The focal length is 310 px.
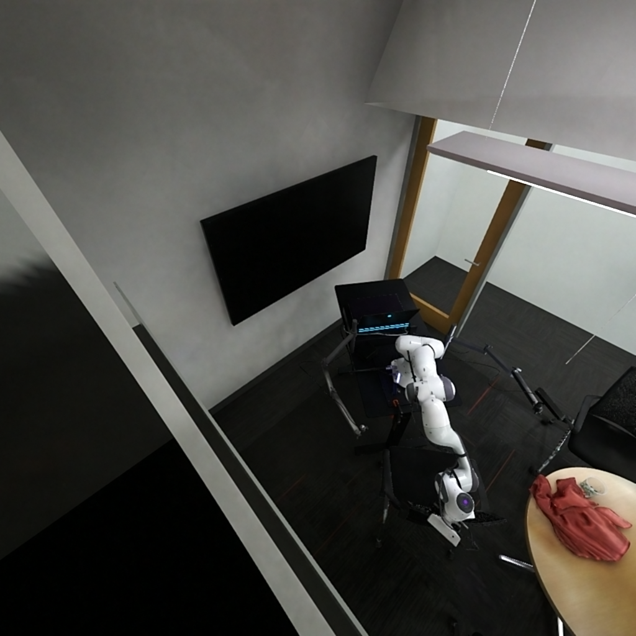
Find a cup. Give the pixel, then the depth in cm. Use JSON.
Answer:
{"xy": [584, 486], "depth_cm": 165.5}

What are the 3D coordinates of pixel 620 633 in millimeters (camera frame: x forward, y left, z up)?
(1331, -1310, -1364)

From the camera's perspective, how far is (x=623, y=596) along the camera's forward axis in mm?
1411

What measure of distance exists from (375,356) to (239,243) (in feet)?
3.805

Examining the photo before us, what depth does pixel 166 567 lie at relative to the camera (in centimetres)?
206.5

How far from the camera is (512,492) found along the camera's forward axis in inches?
92.93

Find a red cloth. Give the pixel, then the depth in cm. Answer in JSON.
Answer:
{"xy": [590, 536], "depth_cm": 151.6}

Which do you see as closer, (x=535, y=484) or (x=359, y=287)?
(x=535, y=484)

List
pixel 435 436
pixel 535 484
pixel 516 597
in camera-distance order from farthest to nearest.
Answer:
pixel 516 597, pixel 535 484, pixel 435 436

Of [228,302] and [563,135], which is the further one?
[228,302]

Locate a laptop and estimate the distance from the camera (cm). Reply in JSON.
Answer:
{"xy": [366, 318], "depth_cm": 193.3}

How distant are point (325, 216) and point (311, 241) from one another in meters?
0.214

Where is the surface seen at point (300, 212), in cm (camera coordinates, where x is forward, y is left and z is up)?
(211.1, 11.7, 72.2)

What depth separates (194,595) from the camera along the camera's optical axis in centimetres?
197.0

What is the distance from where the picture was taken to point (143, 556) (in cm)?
210.8

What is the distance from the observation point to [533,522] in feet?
5.283

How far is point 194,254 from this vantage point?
180.1cm

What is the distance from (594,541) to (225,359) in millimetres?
2460

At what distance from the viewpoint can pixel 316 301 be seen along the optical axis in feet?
9.742

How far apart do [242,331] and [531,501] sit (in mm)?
2134
